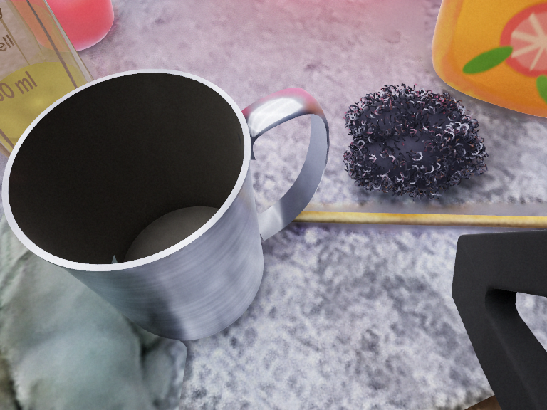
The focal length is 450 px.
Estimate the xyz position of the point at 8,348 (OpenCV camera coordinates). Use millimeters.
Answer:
(-107, 58, 182)

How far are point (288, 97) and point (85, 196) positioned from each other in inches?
3.81

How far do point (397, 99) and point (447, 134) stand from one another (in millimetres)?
32

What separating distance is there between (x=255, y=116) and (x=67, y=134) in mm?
73

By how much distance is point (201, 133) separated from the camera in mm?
189

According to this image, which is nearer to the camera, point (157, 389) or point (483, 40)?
point (157, 389)

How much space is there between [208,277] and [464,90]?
0.197 m

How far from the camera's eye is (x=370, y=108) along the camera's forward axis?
0.232 metres

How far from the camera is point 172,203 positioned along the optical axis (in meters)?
0.236

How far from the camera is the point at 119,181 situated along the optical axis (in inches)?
8.05

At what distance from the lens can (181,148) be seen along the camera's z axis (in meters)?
0.202

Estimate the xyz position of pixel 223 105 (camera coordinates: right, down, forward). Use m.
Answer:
(-0.018, -0.036, 0.161)

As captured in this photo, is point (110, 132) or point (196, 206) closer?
point (110, 132)

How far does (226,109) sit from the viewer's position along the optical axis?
0.527 feet

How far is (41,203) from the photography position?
0.531 ft

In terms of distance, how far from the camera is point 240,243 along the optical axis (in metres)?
0.161

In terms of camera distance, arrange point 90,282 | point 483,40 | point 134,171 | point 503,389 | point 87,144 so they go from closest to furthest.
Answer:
point 503,389, point 90,282, point 87,144, point 134,171, point 483,40

